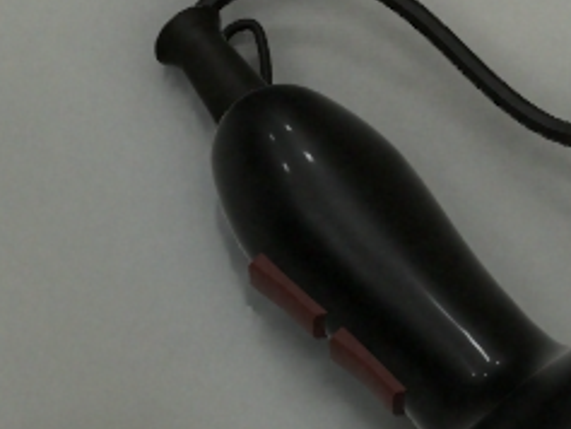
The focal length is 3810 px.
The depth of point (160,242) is 869mm.
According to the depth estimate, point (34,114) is 881mm from the camera.
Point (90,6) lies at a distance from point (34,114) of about 35mm.
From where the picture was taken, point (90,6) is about 901mm away.
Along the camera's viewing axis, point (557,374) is 790mm out.
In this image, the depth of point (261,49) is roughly 886mm.
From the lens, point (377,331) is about 826mm away.
